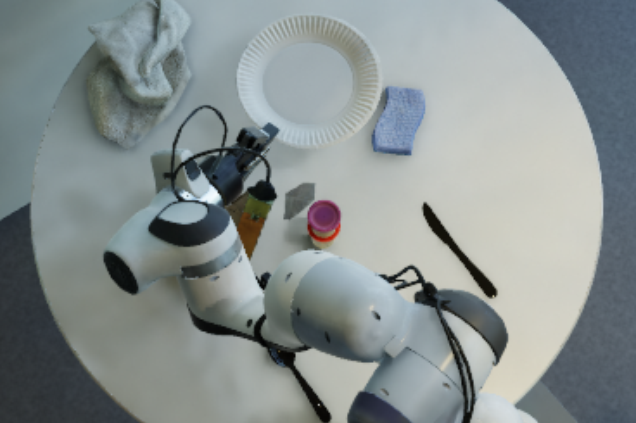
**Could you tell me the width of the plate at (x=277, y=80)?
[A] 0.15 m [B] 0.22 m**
B

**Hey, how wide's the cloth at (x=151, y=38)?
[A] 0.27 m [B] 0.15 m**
B

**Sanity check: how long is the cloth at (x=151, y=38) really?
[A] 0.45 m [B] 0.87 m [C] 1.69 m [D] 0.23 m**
D

